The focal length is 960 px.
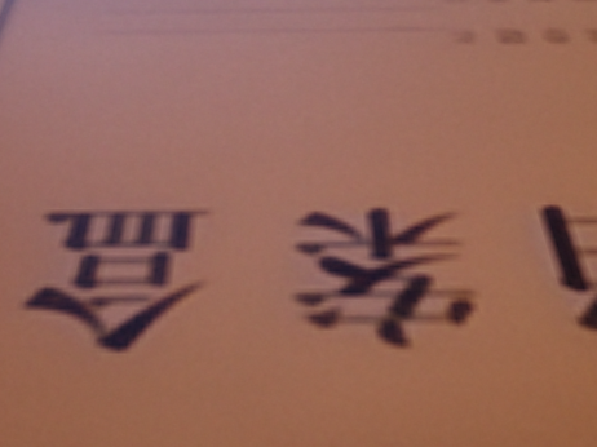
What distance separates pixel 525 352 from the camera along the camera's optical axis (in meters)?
0.15

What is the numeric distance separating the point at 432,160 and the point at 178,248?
5.5 centimetres

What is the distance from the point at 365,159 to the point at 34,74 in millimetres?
77

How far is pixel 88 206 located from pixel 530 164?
0.09 metres

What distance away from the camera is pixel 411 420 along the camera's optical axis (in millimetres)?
143

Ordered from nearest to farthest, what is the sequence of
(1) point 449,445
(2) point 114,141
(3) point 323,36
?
(1) point 449,445 < (2) point 114,141 < (3) point 323,36

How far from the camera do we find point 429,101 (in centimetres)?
20.7

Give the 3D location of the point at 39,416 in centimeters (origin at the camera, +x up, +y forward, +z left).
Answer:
(-2.9, 14.3, 3.9)

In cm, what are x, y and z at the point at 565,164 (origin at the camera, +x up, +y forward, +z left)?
(1.2, 19.2, -5.3)

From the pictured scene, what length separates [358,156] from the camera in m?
0.19

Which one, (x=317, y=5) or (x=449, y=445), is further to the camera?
(x=317, y=5)

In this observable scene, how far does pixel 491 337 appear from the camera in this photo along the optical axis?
15.6 cm

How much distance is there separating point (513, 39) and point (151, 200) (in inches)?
3.88

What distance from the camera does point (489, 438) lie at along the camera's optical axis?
0.14 meters

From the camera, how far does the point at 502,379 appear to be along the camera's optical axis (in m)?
0.15

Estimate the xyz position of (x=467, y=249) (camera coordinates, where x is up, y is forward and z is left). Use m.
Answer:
(-0.005, 0.172, -0.030)

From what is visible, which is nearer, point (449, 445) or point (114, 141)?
point (449, 445)

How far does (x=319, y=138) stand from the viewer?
0.20 metres

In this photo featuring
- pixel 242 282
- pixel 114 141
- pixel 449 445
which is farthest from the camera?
pixel 114 141

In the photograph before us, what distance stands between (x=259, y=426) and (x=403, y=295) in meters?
0.04

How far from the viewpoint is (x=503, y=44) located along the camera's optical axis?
0.23 m

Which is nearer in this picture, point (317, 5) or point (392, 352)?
point (392, 352)
